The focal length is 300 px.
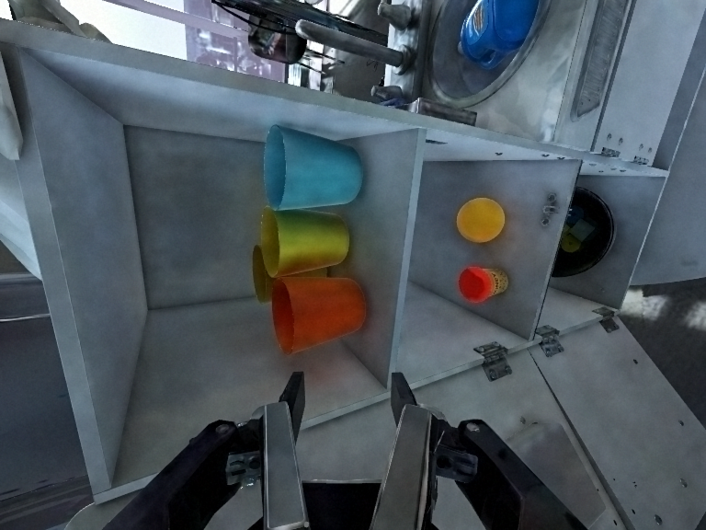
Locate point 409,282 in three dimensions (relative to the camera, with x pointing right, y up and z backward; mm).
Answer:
(118, -35, -617)

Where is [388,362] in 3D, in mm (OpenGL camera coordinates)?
(34, -95, -286)

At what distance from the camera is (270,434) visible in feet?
0.350

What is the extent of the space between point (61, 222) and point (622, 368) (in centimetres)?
69.3

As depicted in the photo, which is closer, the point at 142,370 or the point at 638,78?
the point at 142,370

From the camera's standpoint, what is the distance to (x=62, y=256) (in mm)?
144

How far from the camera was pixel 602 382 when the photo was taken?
43.9 cm

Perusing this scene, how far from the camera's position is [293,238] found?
11.31 inches

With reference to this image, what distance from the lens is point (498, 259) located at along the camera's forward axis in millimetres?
440

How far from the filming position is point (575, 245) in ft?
1.911

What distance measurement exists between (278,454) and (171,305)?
405 millimetres

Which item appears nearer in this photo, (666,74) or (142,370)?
(142,370)

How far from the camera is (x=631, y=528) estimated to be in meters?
0.329

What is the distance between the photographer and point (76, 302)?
157mm

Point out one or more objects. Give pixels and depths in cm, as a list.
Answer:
- yellow cup (301, 244): 29.3 cm
- orange-red cup (301, 301): 26.7 cm
- blue cup (312, 162): 25.7 cm
- ball (491, 221): 39.6 cm

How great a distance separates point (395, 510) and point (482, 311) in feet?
1.439

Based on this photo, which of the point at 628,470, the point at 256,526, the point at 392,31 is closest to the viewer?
the point at 256,526

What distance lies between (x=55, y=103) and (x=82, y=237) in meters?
0.071
